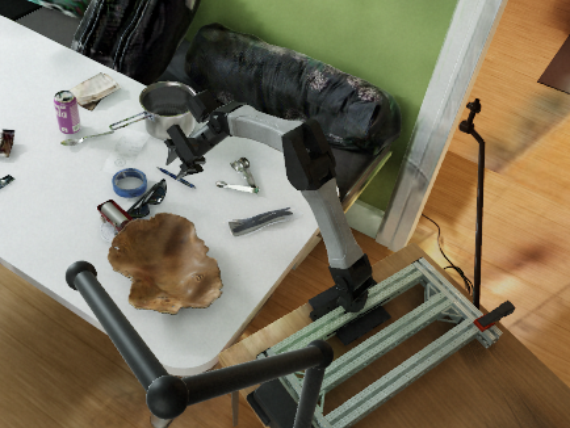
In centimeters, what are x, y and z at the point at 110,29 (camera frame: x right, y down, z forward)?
(-62.6, -66.4, 213.6)

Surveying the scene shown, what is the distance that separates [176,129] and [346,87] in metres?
0.871

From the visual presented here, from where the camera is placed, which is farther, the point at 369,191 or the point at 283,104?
the point at 369,191

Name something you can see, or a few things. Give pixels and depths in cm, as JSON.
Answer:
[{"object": "brown wooden tray", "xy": [159, 284], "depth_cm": 143.5}]

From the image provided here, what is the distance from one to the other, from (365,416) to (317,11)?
4.728 ft

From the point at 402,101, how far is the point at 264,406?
4.361 feet

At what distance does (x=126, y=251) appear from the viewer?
1.454m

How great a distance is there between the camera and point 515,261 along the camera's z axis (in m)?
2.617

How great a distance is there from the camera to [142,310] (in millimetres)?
1398

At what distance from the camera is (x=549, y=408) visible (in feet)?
4.367

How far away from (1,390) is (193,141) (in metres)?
1.189

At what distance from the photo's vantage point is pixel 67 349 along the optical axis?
6.898 ft

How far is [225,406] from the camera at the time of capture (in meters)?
2.033

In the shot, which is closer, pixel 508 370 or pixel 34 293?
pixel 508 370

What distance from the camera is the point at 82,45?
2.152 m

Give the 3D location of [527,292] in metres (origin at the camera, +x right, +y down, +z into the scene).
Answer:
(0.988, 0.319, 2.513)

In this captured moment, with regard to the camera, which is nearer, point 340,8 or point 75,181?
point 75,181

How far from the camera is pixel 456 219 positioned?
274.8 cm
